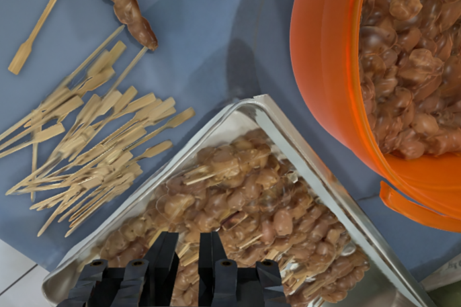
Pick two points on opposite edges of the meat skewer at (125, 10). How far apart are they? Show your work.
True size ≈ 2.2 cm
Edge pixels: (116, 16), (138, 4)
Size in pixels = √((138 - 116)² + (16 - 4)²) = 25 px
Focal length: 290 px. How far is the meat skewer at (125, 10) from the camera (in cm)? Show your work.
Depth = focal length · true size / size in pixels = 290 · 2.2 / 25 = 25.5 cm
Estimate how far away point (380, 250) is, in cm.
33.1
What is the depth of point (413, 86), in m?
0.288
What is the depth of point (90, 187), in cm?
29.6
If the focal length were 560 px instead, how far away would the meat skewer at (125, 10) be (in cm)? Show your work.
Depth = focal length · true size / size in pixels = 560 · 2.2 / 25 = 49.3 cm
